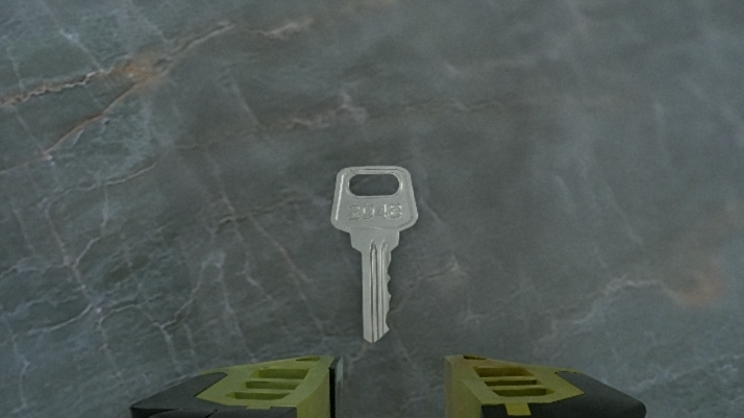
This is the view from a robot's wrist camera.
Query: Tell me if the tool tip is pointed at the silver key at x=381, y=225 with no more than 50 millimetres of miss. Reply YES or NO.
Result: YES.
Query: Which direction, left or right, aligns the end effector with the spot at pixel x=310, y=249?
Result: Left.
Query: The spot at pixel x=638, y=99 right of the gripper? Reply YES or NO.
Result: YES.
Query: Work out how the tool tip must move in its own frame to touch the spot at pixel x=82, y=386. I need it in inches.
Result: 3.4 inches to the left, 0.6 inches down, 1.1 inches forward.
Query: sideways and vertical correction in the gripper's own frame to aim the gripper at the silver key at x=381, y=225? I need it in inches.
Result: 0.1 inches to the left, 1.0 inches up.
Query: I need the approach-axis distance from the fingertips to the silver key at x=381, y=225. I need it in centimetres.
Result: 4.6 centimetres.
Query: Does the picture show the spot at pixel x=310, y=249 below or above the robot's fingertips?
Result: Above.
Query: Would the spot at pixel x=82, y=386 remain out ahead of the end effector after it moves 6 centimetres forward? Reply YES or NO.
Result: NO.
